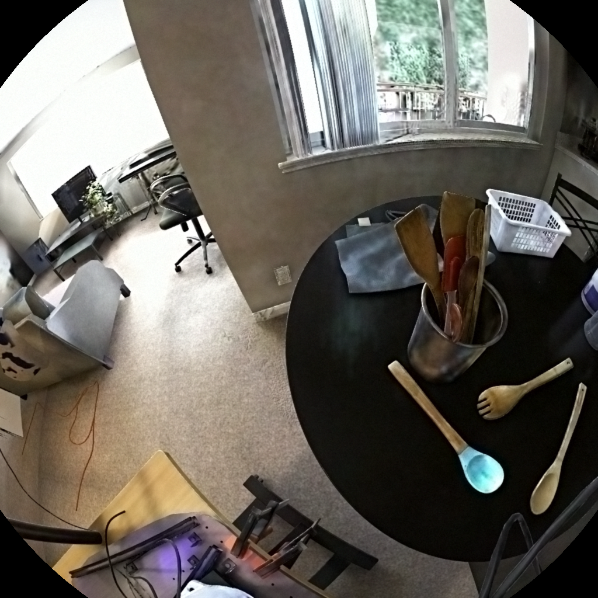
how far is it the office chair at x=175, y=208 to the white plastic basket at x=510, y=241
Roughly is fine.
Approximately 173 cm
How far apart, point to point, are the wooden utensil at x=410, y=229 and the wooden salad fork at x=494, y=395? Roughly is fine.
Approximately 35 cm
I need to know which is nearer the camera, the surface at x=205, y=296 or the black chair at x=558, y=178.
The black chair at x=558, y=178
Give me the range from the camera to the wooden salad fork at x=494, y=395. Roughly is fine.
Approximately 34 cm
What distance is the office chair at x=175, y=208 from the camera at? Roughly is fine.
Approximately 143 cm
